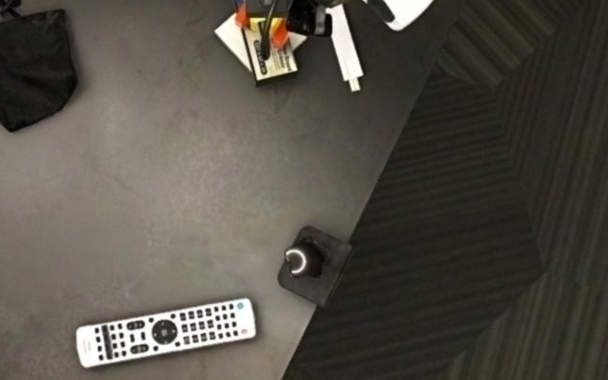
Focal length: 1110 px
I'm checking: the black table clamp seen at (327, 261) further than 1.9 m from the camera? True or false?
false
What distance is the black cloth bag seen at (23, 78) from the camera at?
I'd say 1.31 m.
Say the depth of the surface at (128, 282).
I'd say 1.31 m.
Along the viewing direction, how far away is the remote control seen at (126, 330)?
That's 1.28 m.
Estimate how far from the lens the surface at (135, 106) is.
The surface at (135, 106) sits about 1.33 m away.
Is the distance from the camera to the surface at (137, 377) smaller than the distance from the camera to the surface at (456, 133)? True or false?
true
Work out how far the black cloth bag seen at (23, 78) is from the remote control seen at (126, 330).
That's roughly 0.32 m.
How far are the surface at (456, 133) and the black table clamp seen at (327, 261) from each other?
Approximately 0.98 m.
